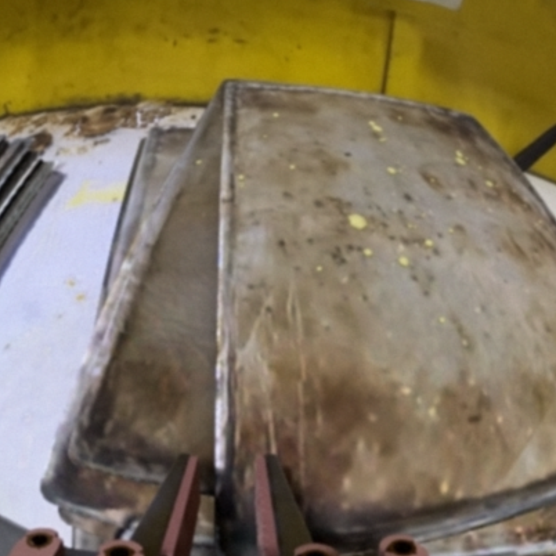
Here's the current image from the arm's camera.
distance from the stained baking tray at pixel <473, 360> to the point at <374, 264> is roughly 3.2 inches
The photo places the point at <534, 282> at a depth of 9.3 inches.
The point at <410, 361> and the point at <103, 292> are 7.9 inches apart.
